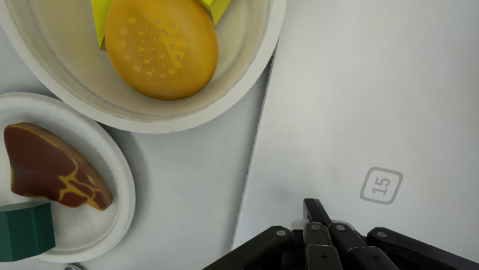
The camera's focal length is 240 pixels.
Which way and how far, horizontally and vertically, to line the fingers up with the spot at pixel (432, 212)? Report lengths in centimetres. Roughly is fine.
right: 11 cm, down: 2 cm
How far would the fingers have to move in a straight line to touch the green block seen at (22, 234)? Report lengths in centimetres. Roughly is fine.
22 cm
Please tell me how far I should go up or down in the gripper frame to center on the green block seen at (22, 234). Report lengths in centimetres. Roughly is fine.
down: 3 cm
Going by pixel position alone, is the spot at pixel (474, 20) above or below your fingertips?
above
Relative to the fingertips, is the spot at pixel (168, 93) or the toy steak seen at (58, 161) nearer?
the spot at pixel (168, 93)
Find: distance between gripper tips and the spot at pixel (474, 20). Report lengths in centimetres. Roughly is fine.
17 cm
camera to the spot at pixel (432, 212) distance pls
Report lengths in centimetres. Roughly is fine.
20 cm
